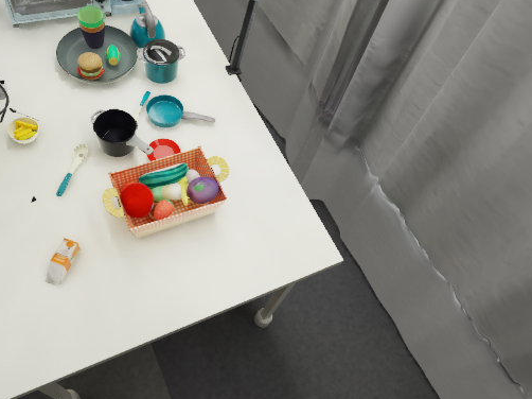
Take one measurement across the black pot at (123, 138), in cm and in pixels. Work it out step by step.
Actual span ≈ 13.0 cm
Opposite edges: (120, 110), (124, 155)
Apparent span = sqrt((124 - 120)^2 + (155 - 110)^2) = 45 px
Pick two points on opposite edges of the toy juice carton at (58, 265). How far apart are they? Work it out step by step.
Actual span ≈ 11.7 cm
Opposite edges: (48, 283), (73, 241)
Apparent span = sqrt((73 - 48)^2 + (283 - 241)^2) = 49 px
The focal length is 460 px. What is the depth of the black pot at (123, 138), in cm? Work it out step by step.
Distance from the camera = focal length * actual span / apparent span = 460 * 13.0 / 45 = 132.9 cm
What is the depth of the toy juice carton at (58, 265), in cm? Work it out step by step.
Distance from the camera = focal length * actual span / apparent span = 460 * 11.7 / 49 = 109.8 cm
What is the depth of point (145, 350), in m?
1.819
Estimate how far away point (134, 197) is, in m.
1.131
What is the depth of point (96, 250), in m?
1.173
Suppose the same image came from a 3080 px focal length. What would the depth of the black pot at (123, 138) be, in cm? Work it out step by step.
Distance from the camera = focal length * actual span / apparent span = 3080 * 13.0 / 45 = 889.8 cm
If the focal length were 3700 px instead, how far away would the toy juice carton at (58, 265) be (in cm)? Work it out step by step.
Distance from the camera = focal length * actual span / apparent span = 3700 * 11.7 / 49 = 883.5 cm
